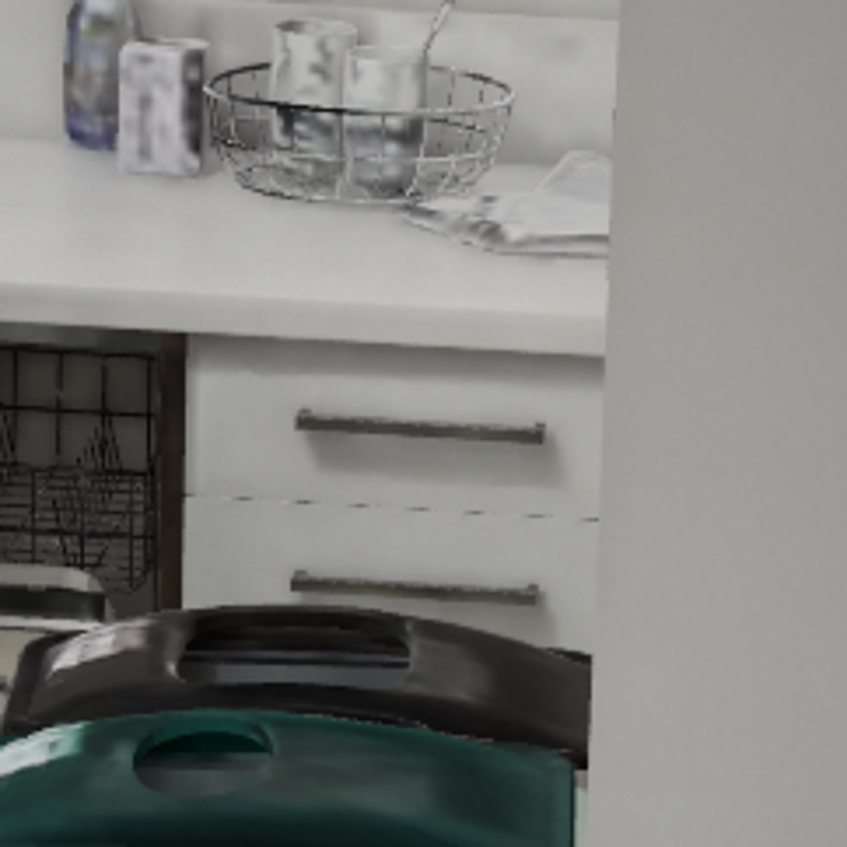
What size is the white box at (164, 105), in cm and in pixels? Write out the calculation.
Physical size ≈ 13.9 cm
Edge pixels: (164, 39), (164, 174)
Apparent size = 174 − 39 = 135 px
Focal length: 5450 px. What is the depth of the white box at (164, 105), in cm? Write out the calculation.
Distance = focal length × physical size ÷ apparent size = 5450 × 13.9 ÷ 135 = 561.1 cm
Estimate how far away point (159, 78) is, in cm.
561.3
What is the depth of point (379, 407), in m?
5.244
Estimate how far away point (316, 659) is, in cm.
488.6
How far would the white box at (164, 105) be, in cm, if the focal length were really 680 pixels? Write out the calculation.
Distance = focal length × physical size ÷ apparent size = 680 × 13.9 ÷ 135 = 70.0 cm
